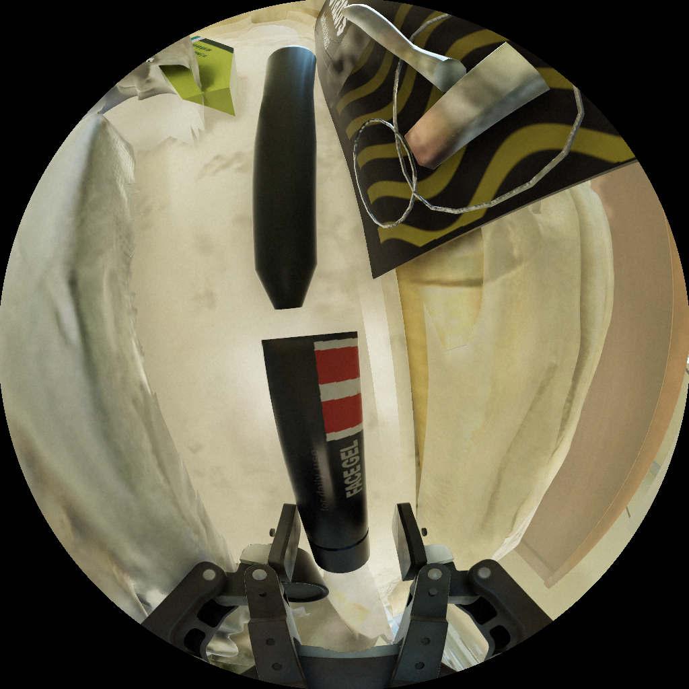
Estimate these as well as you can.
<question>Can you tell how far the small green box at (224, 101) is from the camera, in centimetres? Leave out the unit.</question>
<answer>5</answer>
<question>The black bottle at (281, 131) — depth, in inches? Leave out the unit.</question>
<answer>2</answer>
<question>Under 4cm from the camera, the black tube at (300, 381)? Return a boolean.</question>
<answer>False</answer>
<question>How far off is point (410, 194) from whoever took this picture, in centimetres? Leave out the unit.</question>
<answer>6</answer>
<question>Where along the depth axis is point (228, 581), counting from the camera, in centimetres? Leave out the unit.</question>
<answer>5</answer>
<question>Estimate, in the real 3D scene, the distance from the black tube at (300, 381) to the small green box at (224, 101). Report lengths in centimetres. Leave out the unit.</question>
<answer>13</answer>
